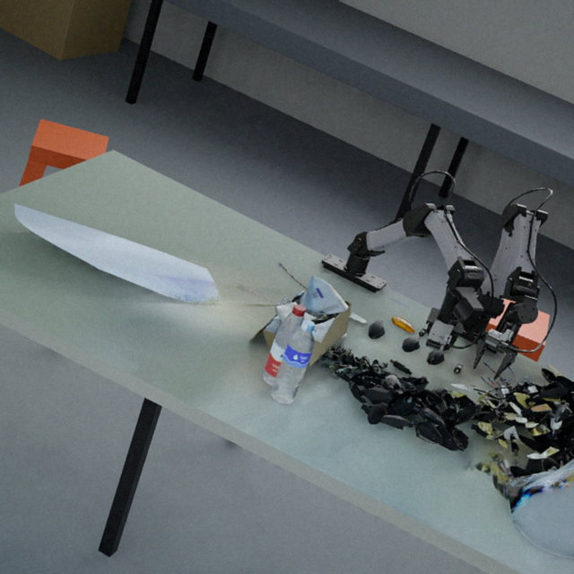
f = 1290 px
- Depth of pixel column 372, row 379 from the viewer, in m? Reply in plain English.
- It's about 3.31 m away.
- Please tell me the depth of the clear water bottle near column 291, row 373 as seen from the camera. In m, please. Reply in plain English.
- It's 3.11 m away.
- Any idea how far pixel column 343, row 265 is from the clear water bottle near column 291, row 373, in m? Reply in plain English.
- My estimate is 0.85 m.
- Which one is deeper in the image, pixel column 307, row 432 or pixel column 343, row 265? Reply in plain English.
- Pixel column 343, row 265 is more distant.
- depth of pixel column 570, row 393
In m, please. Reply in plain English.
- 3.39 m from the camera.
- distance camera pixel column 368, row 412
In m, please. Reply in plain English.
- Looks like 3.23 m.
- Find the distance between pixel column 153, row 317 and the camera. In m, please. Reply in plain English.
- 3.34 m from the camera.
